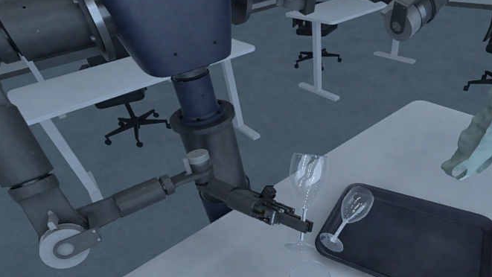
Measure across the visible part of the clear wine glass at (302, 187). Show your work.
Physical size ≈ 6.3 cm
Opposite edges: (291, 186), (322, 189)
Apparent size = sqrt((322 - 291)^2 + (189 - 186)^2) = 31 px
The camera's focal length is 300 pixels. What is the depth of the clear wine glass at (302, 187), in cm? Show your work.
Distance = focal length * physical size / apparent size = 300 * 6.3 / 31 = 61.0 cm
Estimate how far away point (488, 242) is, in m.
0.74
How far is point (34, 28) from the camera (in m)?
0.52
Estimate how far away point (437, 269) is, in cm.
71.4
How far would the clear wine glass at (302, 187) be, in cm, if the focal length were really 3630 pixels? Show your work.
Distance = focal length * physical size / apparent size = 3630 * 6.3 / 31 = 737.7 cm
